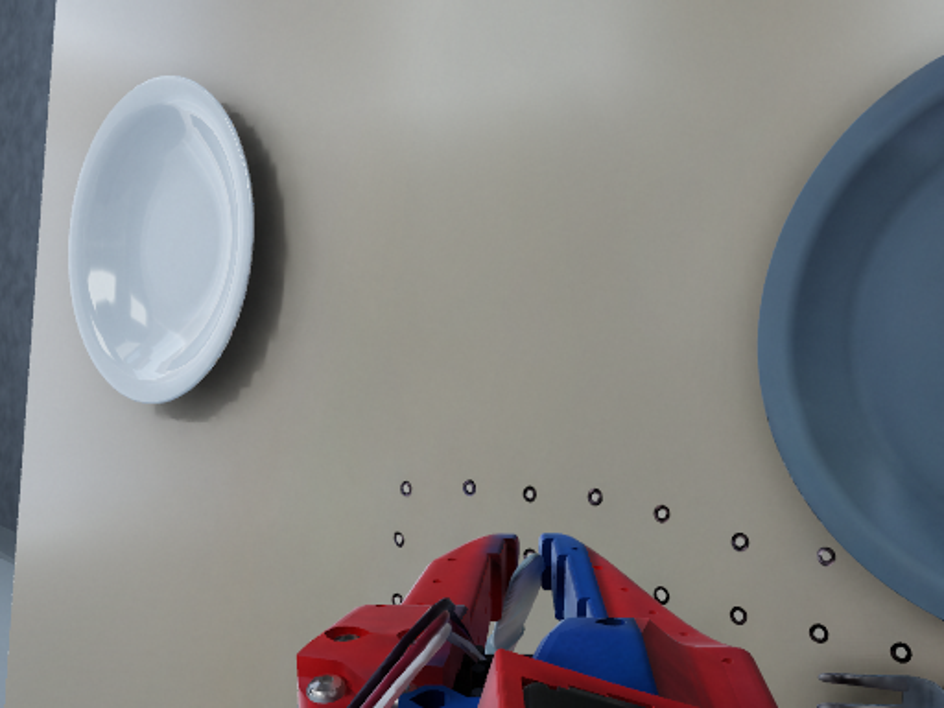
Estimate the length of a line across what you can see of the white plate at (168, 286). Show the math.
Physical size ≈ 17.0 cm
Opposite edges: (161, 76), (161, 403)
Size in pixels = 403 − 76 = 327 px
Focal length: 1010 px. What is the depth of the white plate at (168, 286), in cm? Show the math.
Depth = focal length × physical size / size in pixels = 1010 × 17.0 / 327 = 52.5 cm
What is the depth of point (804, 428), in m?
0.305
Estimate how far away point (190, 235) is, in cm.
53.7
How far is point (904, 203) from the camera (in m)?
0.300
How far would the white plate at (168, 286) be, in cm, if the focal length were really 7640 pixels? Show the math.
Depth = focal length × physical size / size in pixels = 7640 × 17.0 / 327 = 397.2 cm
